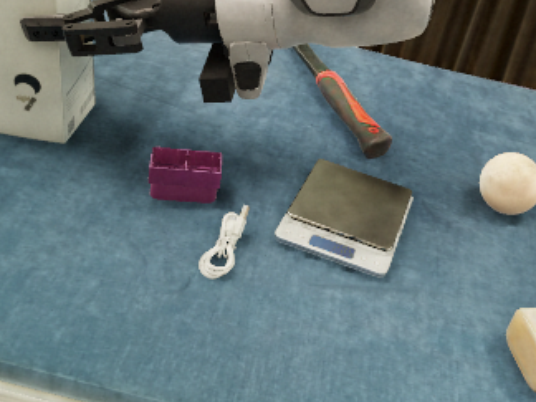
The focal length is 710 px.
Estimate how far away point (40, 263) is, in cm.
55.3
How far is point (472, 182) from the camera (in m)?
0.768
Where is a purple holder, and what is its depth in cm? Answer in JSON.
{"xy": [194, 186], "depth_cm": 63.6}
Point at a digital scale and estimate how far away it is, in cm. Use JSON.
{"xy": [331, 219], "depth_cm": 64.3}
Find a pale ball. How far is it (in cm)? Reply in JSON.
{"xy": [518, 179], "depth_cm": 69.8}
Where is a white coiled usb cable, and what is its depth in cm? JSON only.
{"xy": [232, 225], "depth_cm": 62.2}
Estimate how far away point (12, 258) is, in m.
0.551
